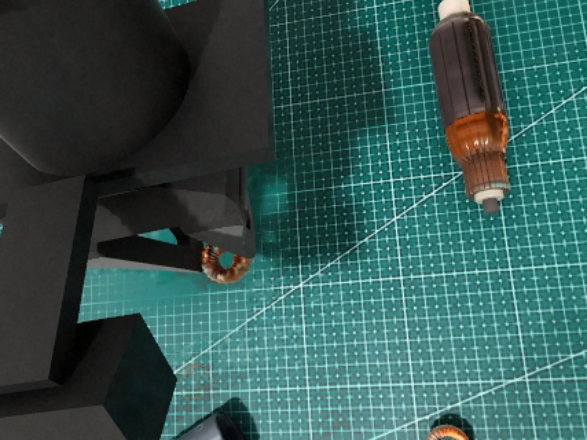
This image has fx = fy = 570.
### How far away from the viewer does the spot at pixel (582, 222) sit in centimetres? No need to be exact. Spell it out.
twenty-seven centimetres

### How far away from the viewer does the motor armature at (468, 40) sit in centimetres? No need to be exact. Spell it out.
twenty-seven centimetres

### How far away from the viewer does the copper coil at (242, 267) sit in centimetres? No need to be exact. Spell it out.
twenty-four centimetres

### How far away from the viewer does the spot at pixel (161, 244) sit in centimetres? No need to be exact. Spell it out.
twenty-two centimetres

